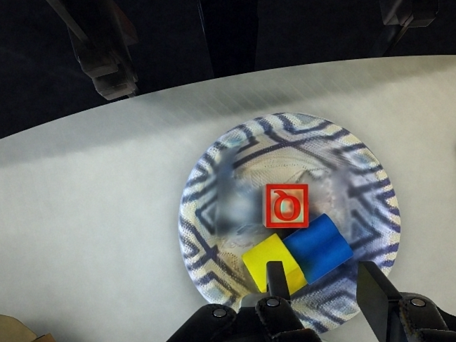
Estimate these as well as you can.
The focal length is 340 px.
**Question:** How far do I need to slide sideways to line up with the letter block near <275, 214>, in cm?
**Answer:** I'd say 1.6 centimeters to the left.

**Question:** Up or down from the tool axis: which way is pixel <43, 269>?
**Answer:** Go down.

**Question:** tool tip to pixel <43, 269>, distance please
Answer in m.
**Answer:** roughly 0.213 meters

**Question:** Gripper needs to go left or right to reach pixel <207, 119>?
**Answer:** Hmm, left.

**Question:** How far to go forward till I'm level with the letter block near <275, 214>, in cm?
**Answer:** The letter block near <275, 214>: 7.3 centimeters.

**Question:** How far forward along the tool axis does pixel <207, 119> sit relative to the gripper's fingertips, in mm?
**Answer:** Around 121 millimeters forward.

